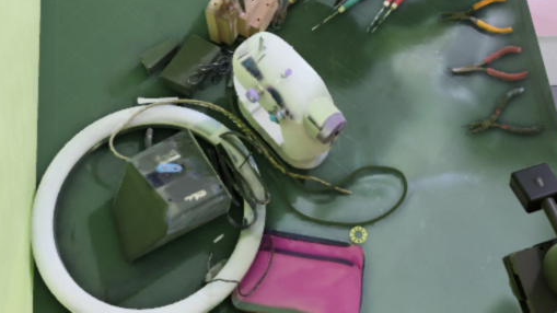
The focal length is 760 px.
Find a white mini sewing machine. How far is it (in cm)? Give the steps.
Location: (293, 105)
Opposite edges: (237, 49), (329, 148)
Apparent size = √((329 − 237)² + (148 − 49)²) = 135 px
Real size ≈ 16.9 cm
Depth = focal length × real size / apparent size = 760 × 16.9 / 135 = 95.1 cm
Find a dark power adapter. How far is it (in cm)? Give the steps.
Location: (194, 56)
Opposite edges: (173, 89), (209, 42)
Apparent size = √((209 − 173)² + (89 − 42)²) = 59 px
Real size ≈ 8.3 cm
Depth = focal length × real size / apparent size = 760 × 8.3 / 59 = 106.9 cm
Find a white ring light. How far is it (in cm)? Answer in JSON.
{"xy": [58, 181], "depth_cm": 98.8}
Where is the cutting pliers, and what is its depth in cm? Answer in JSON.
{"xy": [280, 14], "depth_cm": 112.2}
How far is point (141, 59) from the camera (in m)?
1.090
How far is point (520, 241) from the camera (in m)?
1.006
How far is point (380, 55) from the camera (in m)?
1.108
